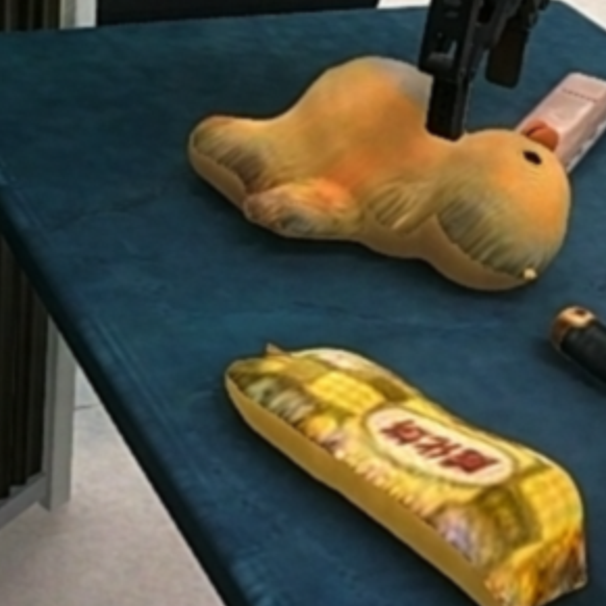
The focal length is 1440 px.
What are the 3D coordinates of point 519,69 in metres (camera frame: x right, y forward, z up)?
(0.134, 0.884, 0.145)

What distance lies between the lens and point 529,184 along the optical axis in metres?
0.835

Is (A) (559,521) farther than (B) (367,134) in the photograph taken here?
No

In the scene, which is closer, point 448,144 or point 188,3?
point 448,144

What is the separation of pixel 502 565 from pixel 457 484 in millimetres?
44

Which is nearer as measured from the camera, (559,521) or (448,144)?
(559,521)

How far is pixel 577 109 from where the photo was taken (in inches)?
41.90

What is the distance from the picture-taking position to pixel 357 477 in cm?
66.6

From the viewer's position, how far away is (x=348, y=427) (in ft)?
2.240

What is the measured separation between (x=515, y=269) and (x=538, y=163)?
64 millimetres

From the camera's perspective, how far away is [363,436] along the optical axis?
26.73 inches

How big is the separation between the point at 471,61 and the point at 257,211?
0.161m

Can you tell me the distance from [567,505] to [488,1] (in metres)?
0.295

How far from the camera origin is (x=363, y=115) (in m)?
0.860

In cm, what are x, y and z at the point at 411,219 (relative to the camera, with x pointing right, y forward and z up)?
(6.5, 85.6, 5.0)

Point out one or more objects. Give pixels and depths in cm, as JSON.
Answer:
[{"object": "yellow biscuit pack", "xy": [486, 490], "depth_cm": 64.4}, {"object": "yellow plush toy", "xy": [336, 138], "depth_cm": 86.4}]

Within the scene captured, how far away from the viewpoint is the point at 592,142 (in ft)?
3.497

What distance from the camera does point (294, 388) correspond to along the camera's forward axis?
703mm
